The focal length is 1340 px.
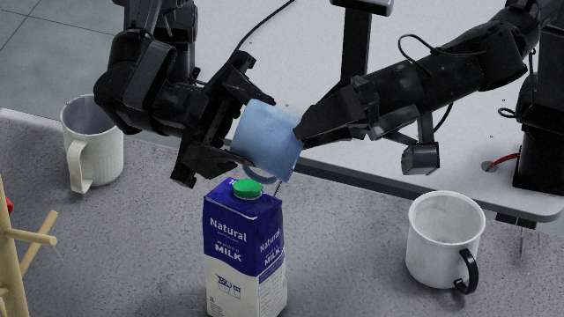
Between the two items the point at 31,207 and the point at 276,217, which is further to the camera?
the point at 31,207

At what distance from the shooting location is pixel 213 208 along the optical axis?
1.506 meters

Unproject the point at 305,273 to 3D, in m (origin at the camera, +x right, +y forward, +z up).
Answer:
(0.029, 1.696, -0.145)

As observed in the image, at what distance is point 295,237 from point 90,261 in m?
0.265

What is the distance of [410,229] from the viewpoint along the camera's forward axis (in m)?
1.664

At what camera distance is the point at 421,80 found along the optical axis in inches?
55.14

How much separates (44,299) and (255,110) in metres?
0.437

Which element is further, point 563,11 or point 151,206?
point 151,206

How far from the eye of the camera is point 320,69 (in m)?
2.157

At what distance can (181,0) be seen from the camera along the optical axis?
1.734 metres

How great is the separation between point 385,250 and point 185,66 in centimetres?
51.3

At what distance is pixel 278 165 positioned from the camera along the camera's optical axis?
1.382m

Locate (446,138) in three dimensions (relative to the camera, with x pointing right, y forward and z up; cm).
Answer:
(25.0, 204.0, 3.0)

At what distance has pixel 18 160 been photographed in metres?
1.837

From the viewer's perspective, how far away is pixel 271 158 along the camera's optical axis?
1380mm

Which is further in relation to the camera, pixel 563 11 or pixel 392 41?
pixel 392 41

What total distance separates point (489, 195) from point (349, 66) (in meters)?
0.278
